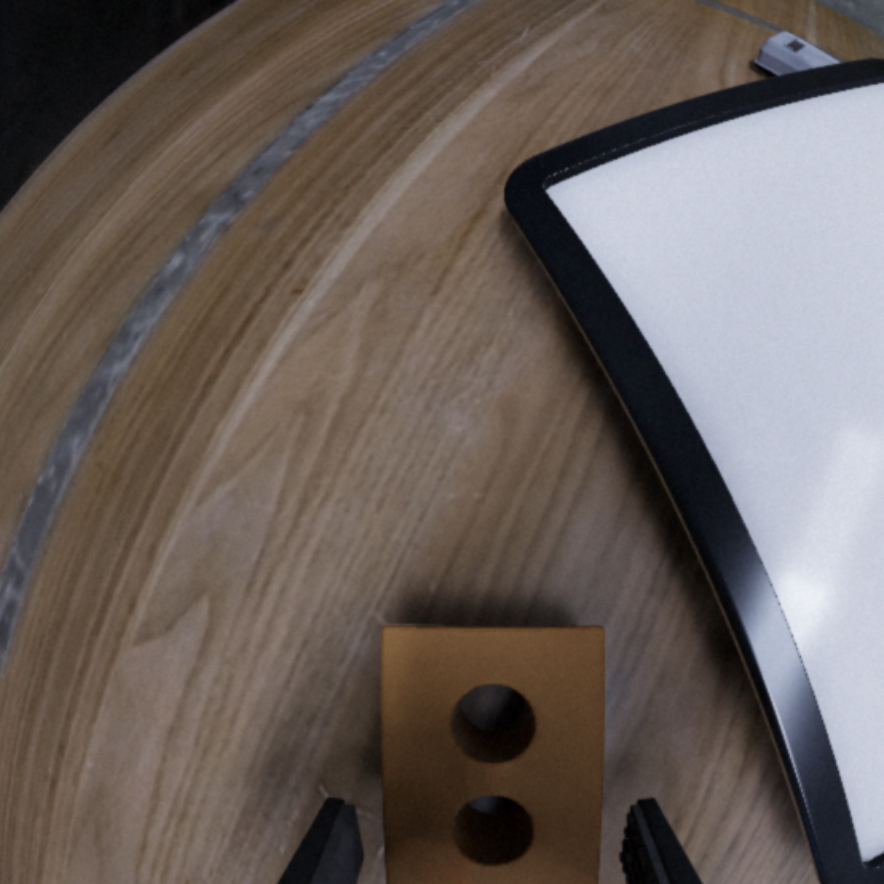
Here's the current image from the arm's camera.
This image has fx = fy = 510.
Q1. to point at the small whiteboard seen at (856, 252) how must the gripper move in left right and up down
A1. right by 12.2 cm / up by 16.4 cm

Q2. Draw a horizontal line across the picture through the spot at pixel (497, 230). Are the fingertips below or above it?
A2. below

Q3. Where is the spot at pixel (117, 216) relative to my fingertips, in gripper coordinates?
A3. left by 20.9 cm / up by 23.0 cm / forward by 10.7 cm

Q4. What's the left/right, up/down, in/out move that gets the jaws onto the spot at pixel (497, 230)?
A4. right by 0.2 cm / up by 18.3 cm / forward by 9.0 cm

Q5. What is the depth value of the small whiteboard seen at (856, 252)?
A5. 12.7 cm

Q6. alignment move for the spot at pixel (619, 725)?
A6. right by 3.9 cm / up by 1.1 cm

